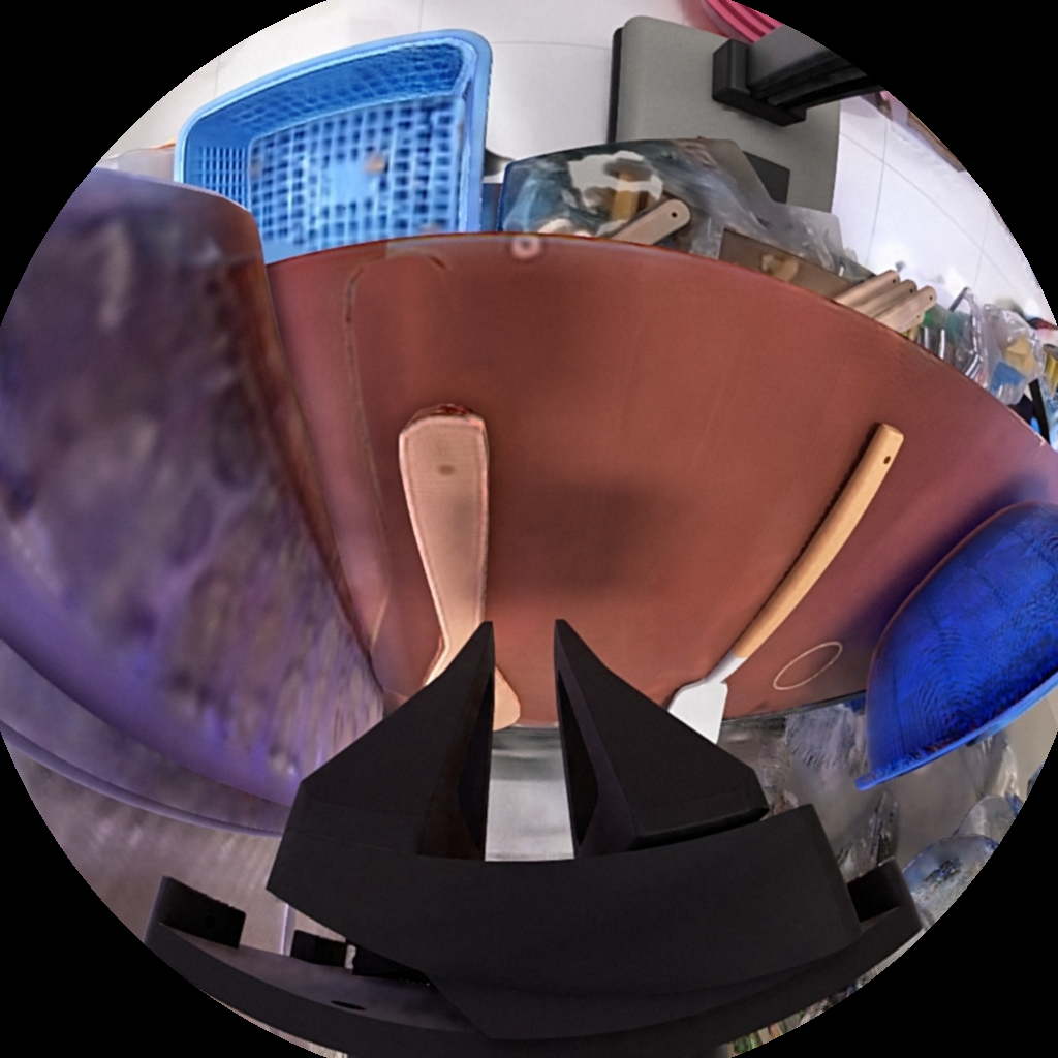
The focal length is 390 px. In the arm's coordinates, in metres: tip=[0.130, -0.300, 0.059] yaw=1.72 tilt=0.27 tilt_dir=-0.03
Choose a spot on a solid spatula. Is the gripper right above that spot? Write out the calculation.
Solid spatula: at (705, 697)
Where the gripper would land: (529, 499)
Offset right in the picture ≈ 0.149 m
Offset up in the picture ≈ -0.195 m
Picture right, in the arm's axes = (cos(yaw), sin(yaw)) = (cos(1.72), sin(1.72)) = (-0.149, 0.989)
Picture up, in the arm's axes = (-sin(yaw), cos(yaw)) = (-0.989, -0.149)
Move = offset right × picture right + offset up × picture up = 0.149 × (-0.149, 0.989) + (-0.195) × (-0.989, -0.149) = (0.171, 0.176) m
New position = tip + move = (0.130, -0.300) + (0.171, 0.176) = (0.301, -0.124) m
Length of the move = √(0.171² + 0.176²) = 0.245 m
Lined up (within 0.02 m)? 0.245 ≥ 0.02, so no
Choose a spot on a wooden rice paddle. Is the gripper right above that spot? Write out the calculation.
Wooden rice paddle: at (438, 471)
Where the gripper would land: (529, 499)
Offset right in the picture ≈ -0.033 m
Offset up in the picture ≈ 0.021 m
Picture right, in the arm's axes = (cos(yaw), sin(yaw)) = (cos(1.72), sin(1.72)) = (-0.149, 0.989)
Picture up, in the arm's axes = (-sin(yaw), cos(yaw)) = (-0.989, -0.149)
Move = offset right × picture right + offset up × picture up = -0.033 × (-0.149, 0.989) + 0.021 × (-0.989, -0.149) = (-0.016, -0.036) m
New position = tip + move = (0.130, -0.300) + (-0.016, -0.036) = (0.114, -0.336) m
Length of the move = √((-0.016)² + (-0.036)²) = 0.039 m
Lined up (within 0.02 m)? 0.039 ≥ 0.02, so no
